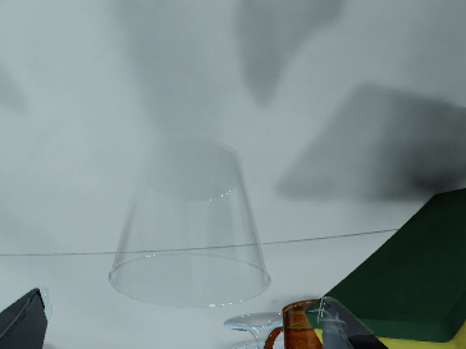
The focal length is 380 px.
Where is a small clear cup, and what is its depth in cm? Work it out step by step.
Location: (197, 179)
Edges: (123, 221), (257, 221)
Apparent size = 257 - 123 = 134 px
True size ~ 4.7 cm
Distance = focal length * true size / apparent size = 380 * 4.7 / 134 = 13.3 cm
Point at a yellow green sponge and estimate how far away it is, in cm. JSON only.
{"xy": [438, 257], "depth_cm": 12.6}
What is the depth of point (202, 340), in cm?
46.3
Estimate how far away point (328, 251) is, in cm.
23.7
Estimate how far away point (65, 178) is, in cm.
16.6
